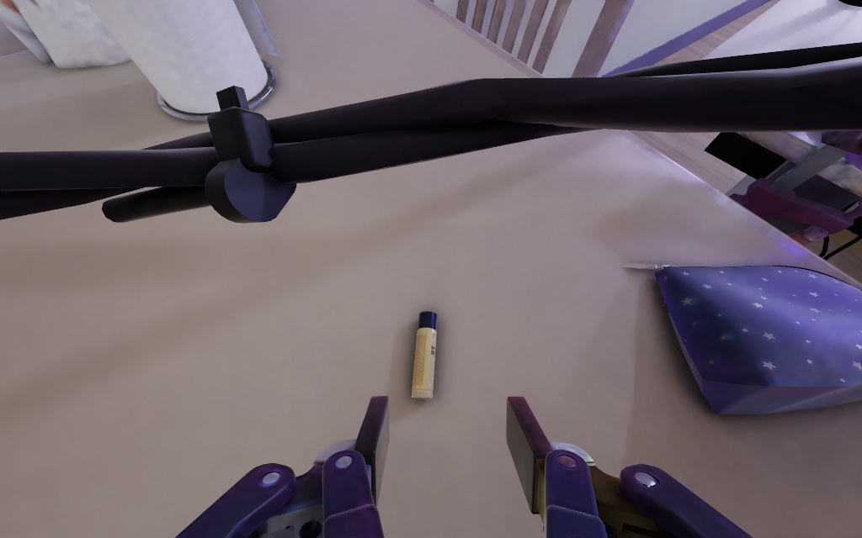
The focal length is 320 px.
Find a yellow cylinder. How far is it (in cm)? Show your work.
Position in the image: (421, 356)
Edge pixels: (421, 398), (428, 327)
Size in pixels = sqrt((428 - 421)**2 + (398 - 327)**2) = 71 px
Physical size ~ 5.4 cm
Depth = focal length * physical size / size in pixels = 320 * 5.4 / 71 = 24.3 cm
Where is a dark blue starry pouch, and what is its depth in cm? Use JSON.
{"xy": [768, 362], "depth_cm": 21.3}
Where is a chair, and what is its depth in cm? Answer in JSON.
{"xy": [602, 34], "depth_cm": 51.6}
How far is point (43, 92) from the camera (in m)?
0.435
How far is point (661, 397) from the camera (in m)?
0.251
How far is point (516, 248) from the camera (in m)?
0.319
